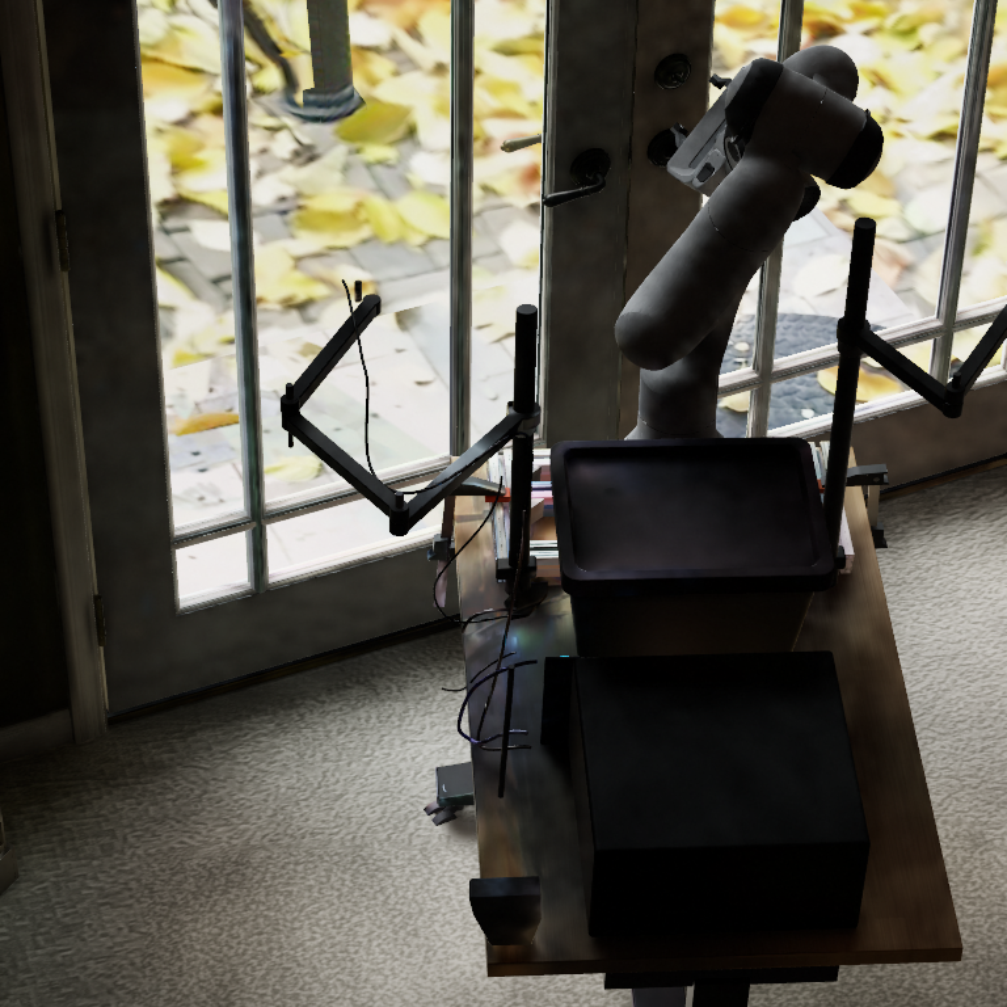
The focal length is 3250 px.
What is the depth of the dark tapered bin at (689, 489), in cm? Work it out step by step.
True size ≈ 36.0 cm
Edge pixels: (554, 519), (824, 513)
Apparent size = √((824 − 554)² + (519 − 513)²) = 270 px
Distance from the camera = focal length × true size ÷ apparent size = 3250 × 36.0 ÷ 270 = 433.3 cm
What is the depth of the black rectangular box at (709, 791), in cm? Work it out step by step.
True size ≈ 36.1 cm
Edge pixels: (574, 796), (858, 787)
Apparent size = √((858 − 574)² + (796 − 787)²) = 284 px
Distance from the camera = focal length × true size ÷ apparent size = 3250 × 36.1 ÷ 284 = 413.1 cm
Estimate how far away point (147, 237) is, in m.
4.76
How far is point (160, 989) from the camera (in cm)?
492.2
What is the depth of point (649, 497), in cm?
435.9
